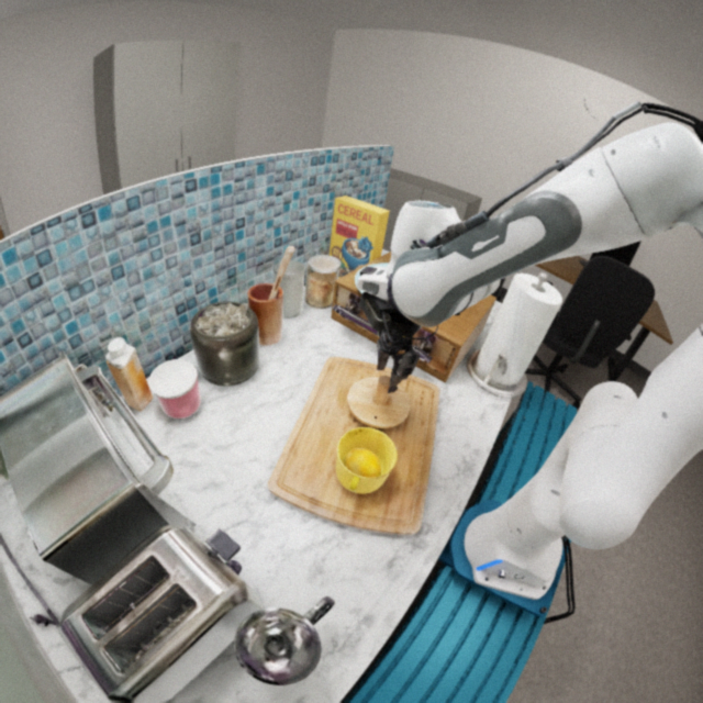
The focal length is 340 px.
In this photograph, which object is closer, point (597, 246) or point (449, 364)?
point (597, 246)

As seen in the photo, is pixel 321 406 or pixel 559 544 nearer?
pixel 559 544

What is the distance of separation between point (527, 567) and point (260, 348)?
80.4 centimetres

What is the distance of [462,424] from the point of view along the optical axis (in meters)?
0.796

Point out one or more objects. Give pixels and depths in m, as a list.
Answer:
- white paper towel roll (529, 310): 0.740 m
- dark round pot (224, 354): 0.720 m
- round wooden lid (379, 413): 0.737 m
- silver toaster oven (87, 509): 0.317 m
- shiny domed lid (282, 657): 0.265 m

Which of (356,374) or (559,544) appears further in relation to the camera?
(356,374)

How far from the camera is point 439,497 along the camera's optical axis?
0.645 metres

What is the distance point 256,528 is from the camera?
0.551 meters

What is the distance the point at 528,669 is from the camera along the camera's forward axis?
871 mm

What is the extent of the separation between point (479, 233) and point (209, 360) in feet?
2.048

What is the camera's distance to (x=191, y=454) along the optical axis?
642 millimetres

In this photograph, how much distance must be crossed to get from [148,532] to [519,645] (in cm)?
71.3

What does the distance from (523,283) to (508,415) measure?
57.27 inches

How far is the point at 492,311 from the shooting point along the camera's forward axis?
1213mm

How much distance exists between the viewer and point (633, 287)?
132.8 cm

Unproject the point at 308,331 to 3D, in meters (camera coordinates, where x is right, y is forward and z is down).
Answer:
(-0.125, 0.987, -0.059)

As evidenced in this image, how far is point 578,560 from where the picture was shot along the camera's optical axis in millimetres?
1262

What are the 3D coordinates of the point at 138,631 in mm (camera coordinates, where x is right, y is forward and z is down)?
(-267, 271, 352)
